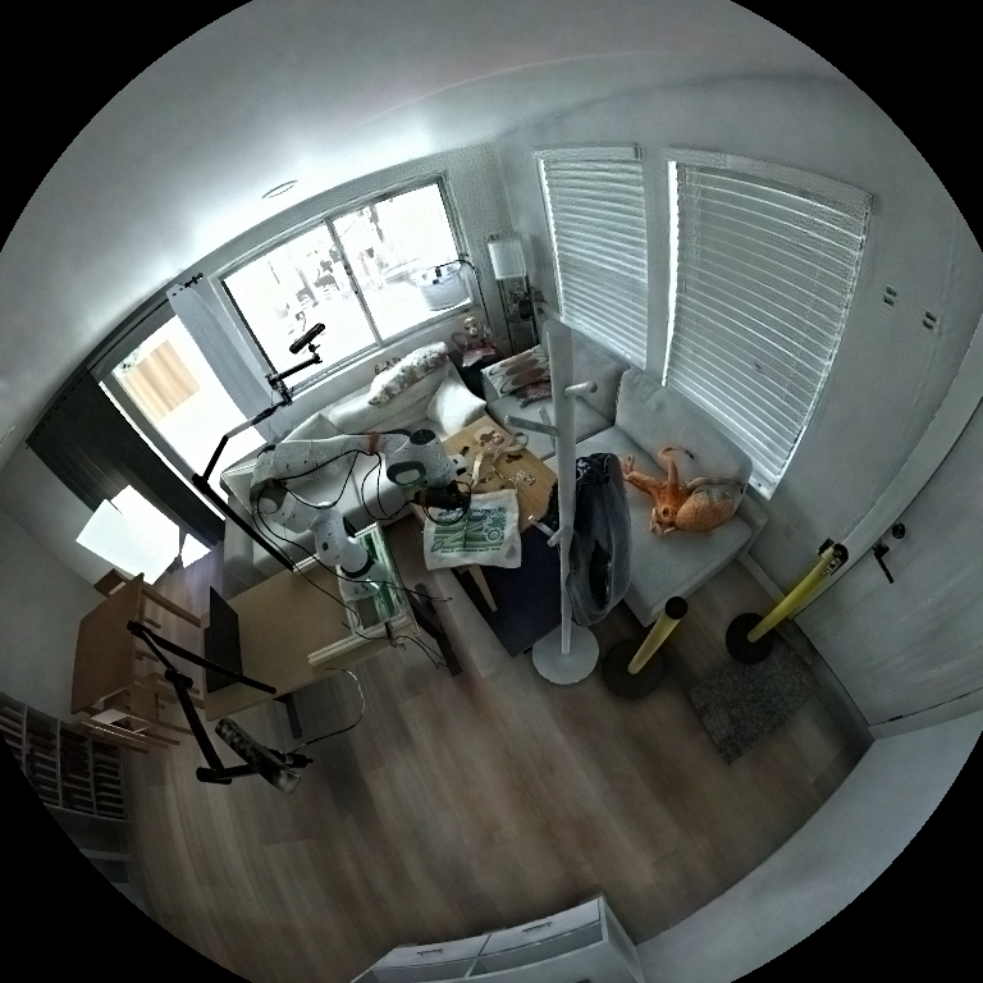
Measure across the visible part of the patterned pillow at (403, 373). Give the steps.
True span ≈ 68.0 cm
Edges: (367, 398), (446, 346)
Apparent span = √((446 − 367)² + (398 − 346)²) = 95 px
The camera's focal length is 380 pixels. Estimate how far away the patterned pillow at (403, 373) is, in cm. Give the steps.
Distance from the camera = focal length × true span ÷ apparent span = 380 × 68.0 ÷ 95 = 272.0 cm
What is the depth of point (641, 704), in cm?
158.0
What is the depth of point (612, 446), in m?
2.109
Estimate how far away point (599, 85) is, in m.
0.740
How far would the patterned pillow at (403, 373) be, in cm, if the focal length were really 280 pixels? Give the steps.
Distance from the camera = focal length × true span ÷ apparent span = 280 × 68.0 ÷ 95 = 200.4 cm
